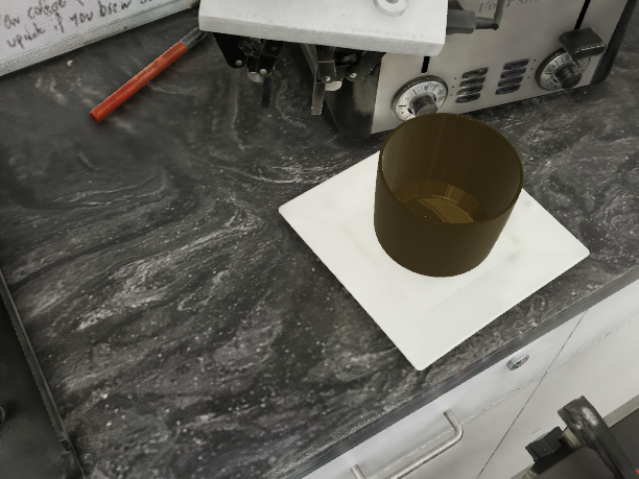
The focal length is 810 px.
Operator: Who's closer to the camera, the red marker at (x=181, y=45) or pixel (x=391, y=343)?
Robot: pixel (x=391, y=343)
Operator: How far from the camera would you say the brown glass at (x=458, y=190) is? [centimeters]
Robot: approx. 68.3 centimetres
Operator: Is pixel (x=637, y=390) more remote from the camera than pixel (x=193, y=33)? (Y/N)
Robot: Y
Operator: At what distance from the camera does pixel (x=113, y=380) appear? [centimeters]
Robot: approx. 59.6 centimetres
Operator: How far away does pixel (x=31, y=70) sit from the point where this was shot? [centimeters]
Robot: approx. 76.8 centimetres
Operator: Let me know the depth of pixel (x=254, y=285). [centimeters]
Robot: approx. 64.6 centimetres
